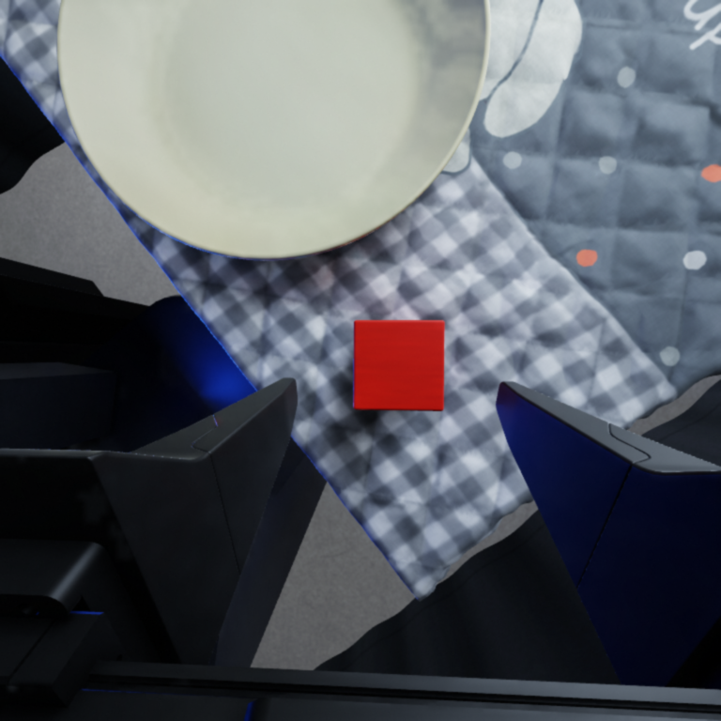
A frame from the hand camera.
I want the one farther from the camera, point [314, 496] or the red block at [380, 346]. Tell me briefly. Point [314, 496] lies farther out.
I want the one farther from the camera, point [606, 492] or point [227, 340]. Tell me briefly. Point [227, 340] lies farther out.
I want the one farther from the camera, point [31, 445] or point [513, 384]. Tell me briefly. Point [31, 445] lies farther out.
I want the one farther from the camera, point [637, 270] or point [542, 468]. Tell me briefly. Point [637, 270] lies farther out.
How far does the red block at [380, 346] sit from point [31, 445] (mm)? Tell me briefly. I get 736 mm.
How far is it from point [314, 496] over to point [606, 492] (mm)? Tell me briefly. My estimate is 482 mm.
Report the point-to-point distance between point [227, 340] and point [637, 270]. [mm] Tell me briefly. I'd say 212 mm.
